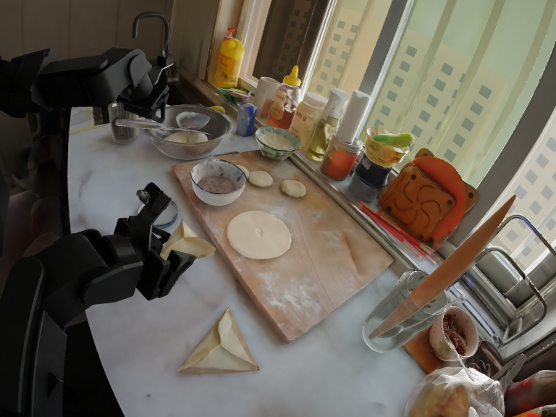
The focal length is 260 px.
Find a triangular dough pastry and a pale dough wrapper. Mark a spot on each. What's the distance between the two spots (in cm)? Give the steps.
Triangular dough pastry: pixel (213, 353), depth ≈ 31.4 cm
Pale dough wrapper: pixel (255, 234), depth ≈ 49.1 cm
Gap across the image ≈ 15.7 cm
Depth gap = 49.1 − 31.4 = 17.7 cm
Total distance = √(gap across the image² + depth gap²) = √(15.7² + 17.7²) = 23.7 cm
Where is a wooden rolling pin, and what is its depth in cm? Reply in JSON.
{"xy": [457, 267], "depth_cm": 29.1}
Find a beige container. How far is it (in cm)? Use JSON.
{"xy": [308, 122], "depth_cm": 69.8}
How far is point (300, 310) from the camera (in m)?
0.398
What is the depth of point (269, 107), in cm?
84.5
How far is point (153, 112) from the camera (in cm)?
44.0
